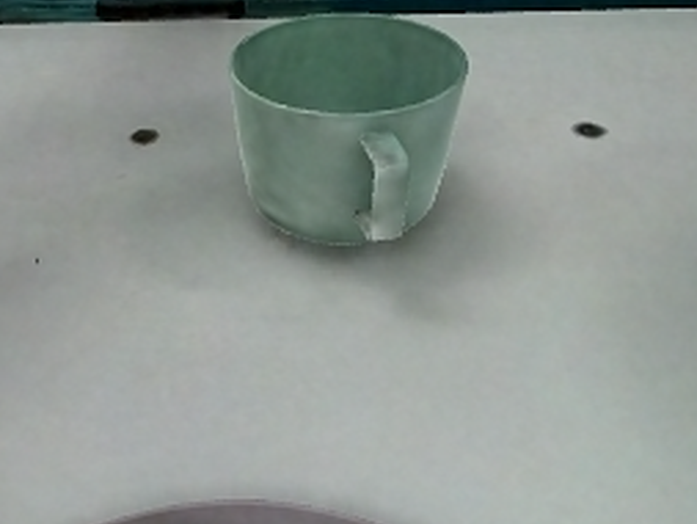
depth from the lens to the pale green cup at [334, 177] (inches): 14.5
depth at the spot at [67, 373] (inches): 13.0
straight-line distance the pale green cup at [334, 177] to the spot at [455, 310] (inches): 3.5
